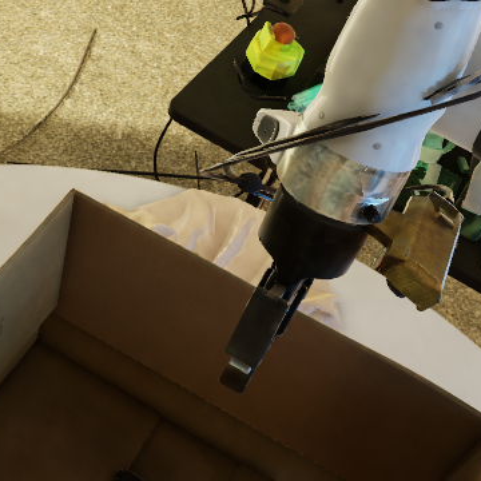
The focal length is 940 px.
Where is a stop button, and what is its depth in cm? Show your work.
Pixel: (282, 51)
Edges: (258, 86), (288, 25)
Size in the image = sqrt((288 - 258)^2 + (86 - 25)^2) = 68 px
True size ≈ 10.7 cm
Depth = focal length * true size / size in the image = 940 * 10.7 / 68 = 147.9 cm
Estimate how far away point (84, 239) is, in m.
0.960
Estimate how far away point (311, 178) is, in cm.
65.5
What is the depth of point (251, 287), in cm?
89.6
